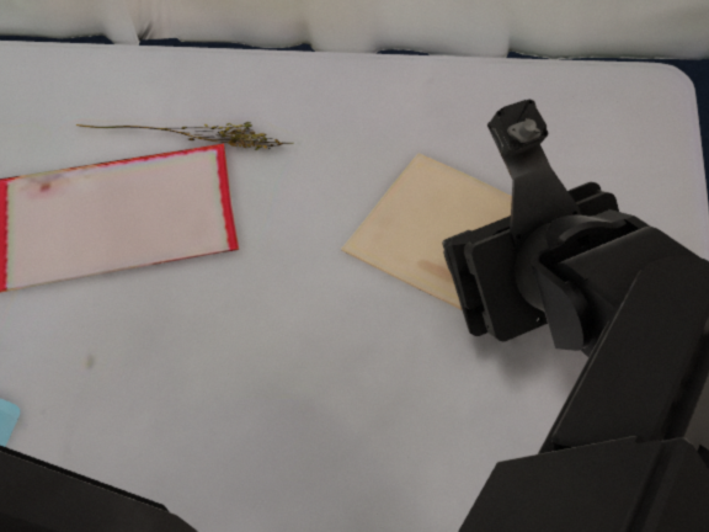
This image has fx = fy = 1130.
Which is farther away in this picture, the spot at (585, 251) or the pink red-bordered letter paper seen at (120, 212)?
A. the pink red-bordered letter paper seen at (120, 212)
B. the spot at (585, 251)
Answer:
A
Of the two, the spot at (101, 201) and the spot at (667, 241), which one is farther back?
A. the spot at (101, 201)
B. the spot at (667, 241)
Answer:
A
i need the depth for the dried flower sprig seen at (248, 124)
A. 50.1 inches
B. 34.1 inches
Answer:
B
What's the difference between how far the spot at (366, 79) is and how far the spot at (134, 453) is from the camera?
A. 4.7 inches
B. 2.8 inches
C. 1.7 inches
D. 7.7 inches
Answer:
D
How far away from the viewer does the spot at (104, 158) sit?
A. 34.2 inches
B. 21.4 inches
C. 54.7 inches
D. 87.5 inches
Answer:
A
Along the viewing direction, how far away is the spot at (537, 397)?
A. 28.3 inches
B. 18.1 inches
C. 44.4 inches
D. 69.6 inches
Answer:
A
